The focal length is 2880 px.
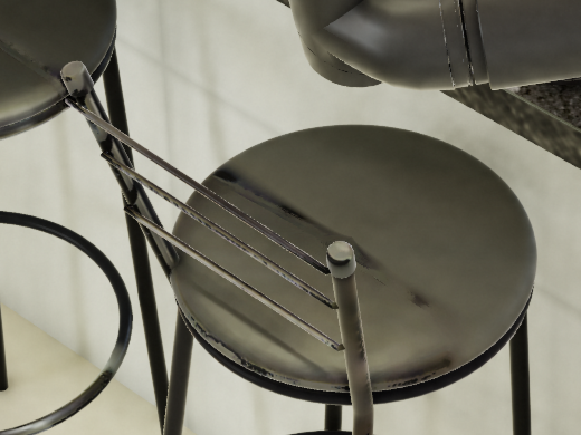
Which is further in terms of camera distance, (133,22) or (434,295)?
(133,22)

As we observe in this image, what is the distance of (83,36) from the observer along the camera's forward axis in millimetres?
2814

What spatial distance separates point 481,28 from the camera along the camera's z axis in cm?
178.0

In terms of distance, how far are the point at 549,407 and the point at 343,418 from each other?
351 millimetres

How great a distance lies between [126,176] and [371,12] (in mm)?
753

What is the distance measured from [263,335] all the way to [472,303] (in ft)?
0.615

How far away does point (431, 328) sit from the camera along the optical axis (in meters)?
2.524

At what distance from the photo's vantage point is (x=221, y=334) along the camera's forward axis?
8.298ft

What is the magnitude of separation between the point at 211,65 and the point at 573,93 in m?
0.754

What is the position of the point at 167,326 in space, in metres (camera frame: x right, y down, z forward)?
(-0.143, 0.126, 3.324)

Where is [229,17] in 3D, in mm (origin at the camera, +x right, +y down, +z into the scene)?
(-61, -201, 2886)

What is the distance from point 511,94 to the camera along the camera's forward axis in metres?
2.272

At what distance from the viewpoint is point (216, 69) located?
295.6 centimetres

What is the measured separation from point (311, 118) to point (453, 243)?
1.118 feet

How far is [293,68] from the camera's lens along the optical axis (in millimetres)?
2859

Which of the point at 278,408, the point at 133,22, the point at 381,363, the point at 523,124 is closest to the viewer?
the point at 523,124

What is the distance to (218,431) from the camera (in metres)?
3.379

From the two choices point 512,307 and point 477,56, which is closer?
point 477,56

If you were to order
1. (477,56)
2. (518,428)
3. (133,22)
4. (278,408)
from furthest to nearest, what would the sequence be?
(278,408)
(133,22)
(518,428)
(477,56)

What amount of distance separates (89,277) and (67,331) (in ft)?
0.456

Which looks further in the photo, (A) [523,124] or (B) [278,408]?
(B) [278,408]

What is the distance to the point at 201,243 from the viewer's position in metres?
2.605

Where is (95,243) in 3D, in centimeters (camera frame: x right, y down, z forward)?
(-22.6, 3.0, 333.3)
